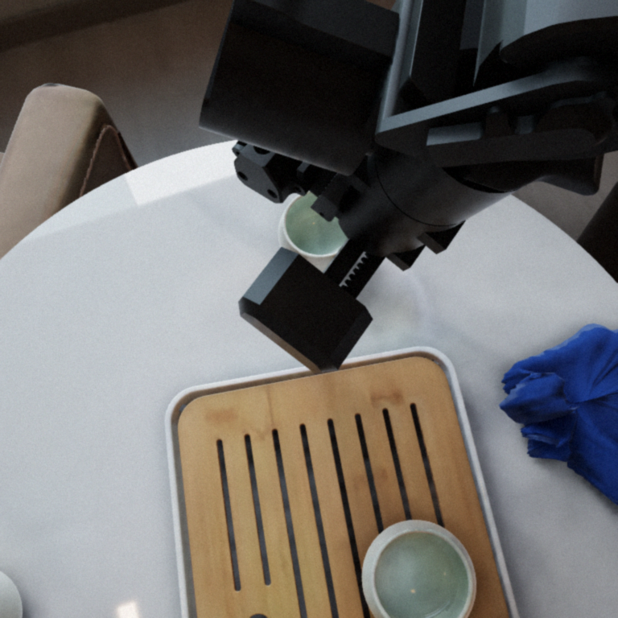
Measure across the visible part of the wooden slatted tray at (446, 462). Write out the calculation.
Real span ≈ 18.9 cm
Opposite edges: (186, 515), (474, 485)
Span in the image = √((474 - 186)² + (515 - 485)²) = 290 px
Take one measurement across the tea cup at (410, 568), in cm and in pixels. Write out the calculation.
Real span ≈ 6.3 cm
Opposite edges: (362, 568), (473, 568)
Span in the image = 473 - 362 = 111 px
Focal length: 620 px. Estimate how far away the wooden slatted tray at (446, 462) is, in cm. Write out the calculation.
Depth = focal length × real span / span in the image = 620 × 18.9 / 290 = 40.4 cm
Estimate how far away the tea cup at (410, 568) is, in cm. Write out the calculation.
Depth = focal length × real span / span in the image = 620 × 6.3 / 111 = 35.2 cm
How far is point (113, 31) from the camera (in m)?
1.54
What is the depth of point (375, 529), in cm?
39.7
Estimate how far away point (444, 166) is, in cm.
19.3
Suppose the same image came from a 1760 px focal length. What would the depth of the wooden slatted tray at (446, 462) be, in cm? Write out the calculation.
Depth = focal length × real span / span in the image = 1760 × 18.9 / 290 = 114.7 cm
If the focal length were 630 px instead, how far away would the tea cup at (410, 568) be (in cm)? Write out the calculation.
Depth = focal length × real span / span in the image = 630 × 6.3 / 111 = 35.8 cm
